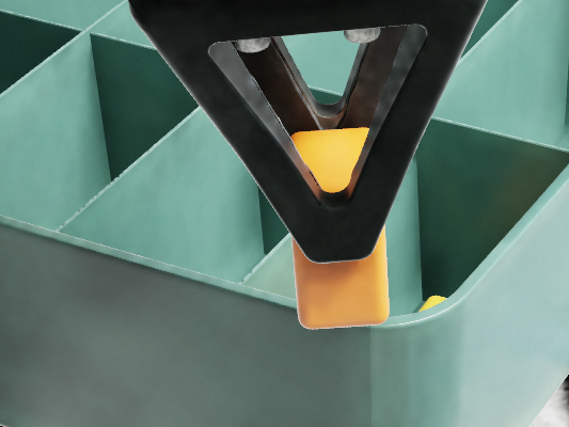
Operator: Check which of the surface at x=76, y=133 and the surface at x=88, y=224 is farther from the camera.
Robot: The surface at x=76, y=133 lies farther out.
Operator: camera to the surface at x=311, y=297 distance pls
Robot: I'd say 44 cm.
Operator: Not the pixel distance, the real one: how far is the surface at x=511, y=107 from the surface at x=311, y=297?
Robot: 23 cm
